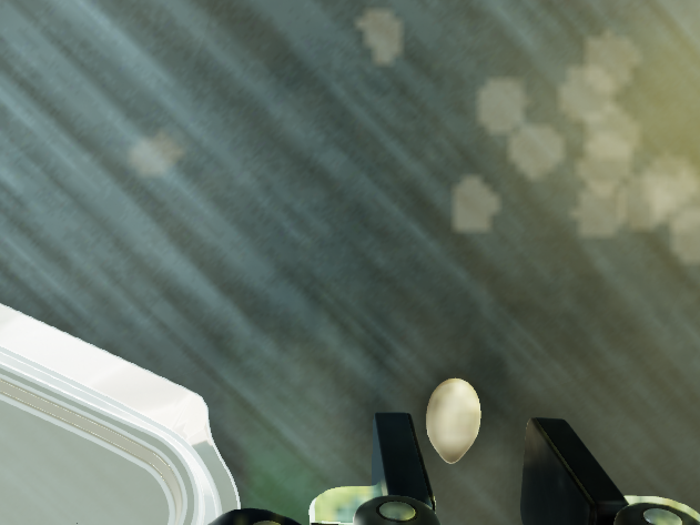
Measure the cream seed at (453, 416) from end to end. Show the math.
Actual size ≈ 1.9 cm
Endpoints: (453, 378), (453, 462)
Size in the image = 462 − 378 = 84 px
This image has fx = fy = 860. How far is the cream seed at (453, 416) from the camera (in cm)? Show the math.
Depth = focal length × actual size ÷ size in the image = 860 × 1.9 ÷ 84 = 19.5 cm
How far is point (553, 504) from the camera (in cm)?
14.6
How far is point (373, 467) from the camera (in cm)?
16.3
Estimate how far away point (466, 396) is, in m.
0.179
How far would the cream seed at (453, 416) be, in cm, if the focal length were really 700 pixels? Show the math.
Depth = focal length × actual size ÷ size in the image = 700 × 1.9 ÷ 84 = 15.8 cm
